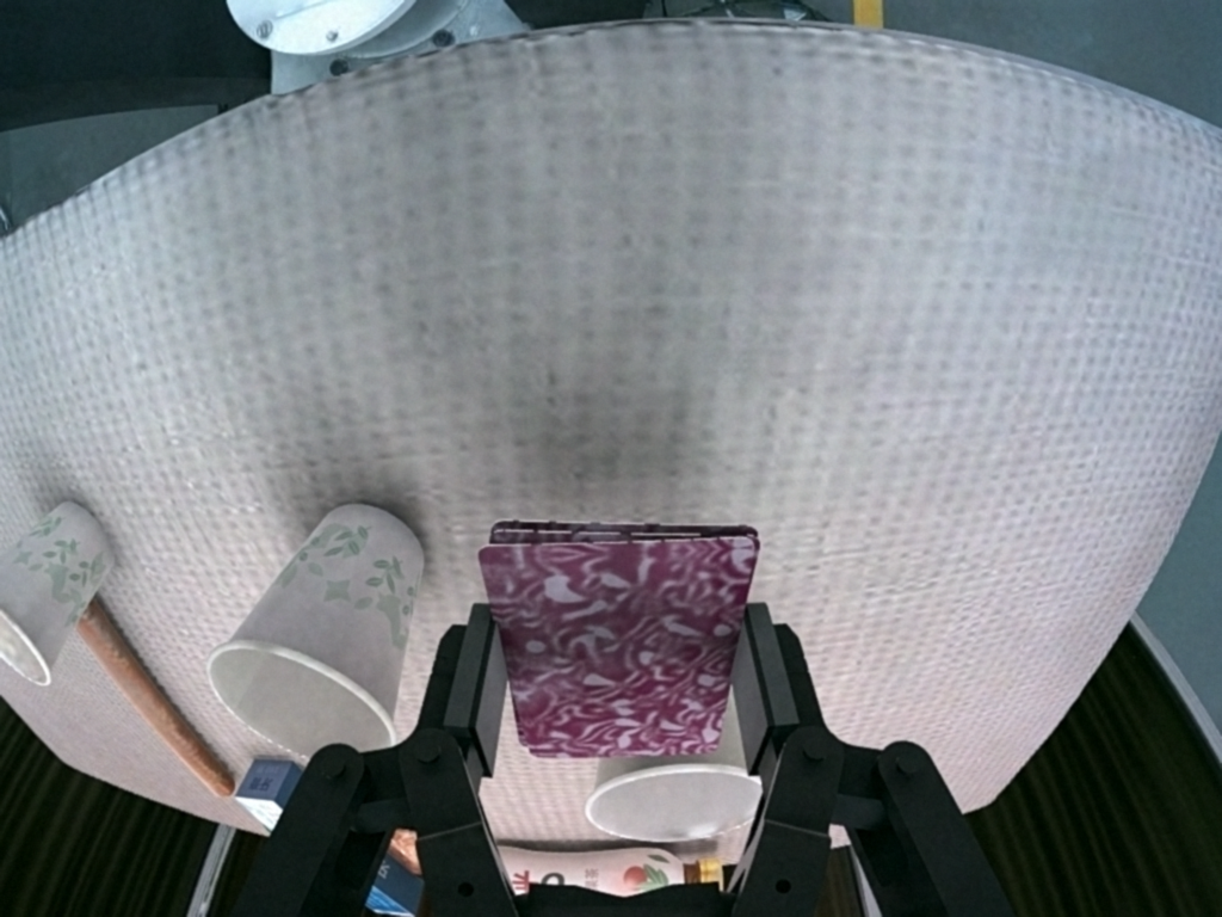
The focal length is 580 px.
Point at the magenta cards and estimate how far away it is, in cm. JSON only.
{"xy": [619, 682], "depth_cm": 13.9}
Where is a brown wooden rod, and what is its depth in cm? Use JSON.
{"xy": [115, 656], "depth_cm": 27.8}
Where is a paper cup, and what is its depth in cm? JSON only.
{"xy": [61, 554], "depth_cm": 20.5}
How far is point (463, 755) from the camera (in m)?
0.100
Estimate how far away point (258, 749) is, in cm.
35.7
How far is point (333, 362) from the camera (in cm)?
19.3
